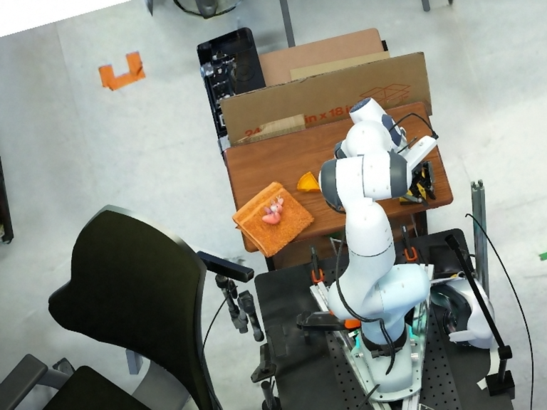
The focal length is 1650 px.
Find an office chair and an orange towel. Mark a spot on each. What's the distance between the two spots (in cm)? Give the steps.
Office chair: at (147, 314), depth ≈ 442.5 cm
Orange towel: at (272, 240), depth ≈ 459.1 cm
Difference across the image ≈ 38.0 cm
Depth difference = 459.1 - 442.5 = 16.6 cm
Distance = sqrt(difference across the image^2 + depth difference^2) = sqrt(38.0^2 + 16.6^2) = 41.5 cm
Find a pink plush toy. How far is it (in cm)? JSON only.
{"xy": [273, 219], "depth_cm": 459.3}
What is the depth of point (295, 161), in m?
4.742
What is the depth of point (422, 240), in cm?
460.6
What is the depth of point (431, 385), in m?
4.378
